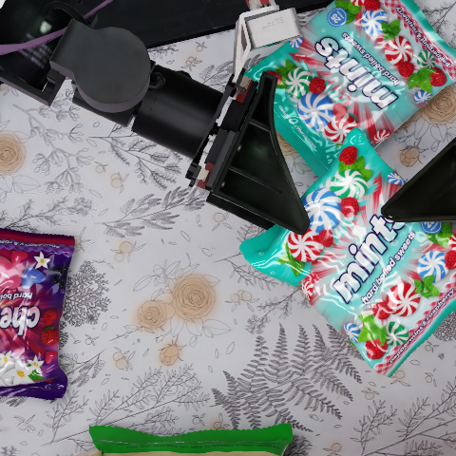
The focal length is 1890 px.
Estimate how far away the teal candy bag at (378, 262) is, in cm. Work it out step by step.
Real size ≈ 14.7 cm
Endpoints: (303, 194), (442, 321)
Size in the image = √((442 − 303)² + (321 − 194)²) = 188 px
Depth = focal length × real size ÷ size in the image = 1890 × 14.7 ÷ 188 = 147.8 cm
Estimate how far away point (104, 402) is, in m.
1.734
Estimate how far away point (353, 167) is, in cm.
145.6
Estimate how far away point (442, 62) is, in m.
1.739
